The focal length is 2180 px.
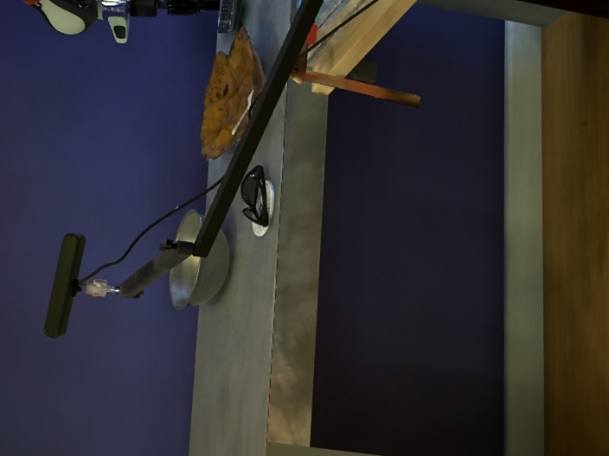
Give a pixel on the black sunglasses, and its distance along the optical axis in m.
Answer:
(257,172), 4.082 m

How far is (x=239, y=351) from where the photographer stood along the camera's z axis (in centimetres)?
407.7

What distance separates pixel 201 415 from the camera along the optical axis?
4240 millimetres

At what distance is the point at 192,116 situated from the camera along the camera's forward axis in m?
4.49

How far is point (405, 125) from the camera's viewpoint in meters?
4.67

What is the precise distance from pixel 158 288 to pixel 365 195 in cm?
51.4

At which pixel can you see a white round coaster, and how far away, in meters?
[258,229], 4.054 meters

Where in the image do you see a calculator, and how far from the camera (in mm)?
(232, 23), 4350 mm

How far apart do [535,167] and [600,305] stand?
44.9 centimetres

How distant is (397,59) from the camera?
4.71m

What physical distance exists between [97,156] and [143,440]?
0.58m

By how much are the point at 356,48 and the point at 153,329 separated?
3.004 feet

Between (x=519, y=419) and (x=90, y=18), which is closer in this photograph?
(x=90, y=18)

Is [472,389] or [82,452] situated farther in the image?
[472,389]

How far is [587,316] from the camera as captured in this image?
4.45 m

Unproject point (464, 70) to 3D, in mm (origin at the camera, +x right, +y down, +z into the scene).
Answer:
(348, -344, 4760)

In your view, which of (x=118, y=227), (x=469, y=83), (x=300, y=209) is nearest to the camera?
(x=300, y=209)

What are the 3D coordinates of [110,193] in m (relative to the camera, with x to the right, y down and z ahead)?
(-0.389, -0.070, 4.374)

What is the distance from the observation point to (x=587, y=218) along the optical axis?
450.8 centimetres

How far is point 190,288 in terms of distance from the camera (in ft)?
14.11
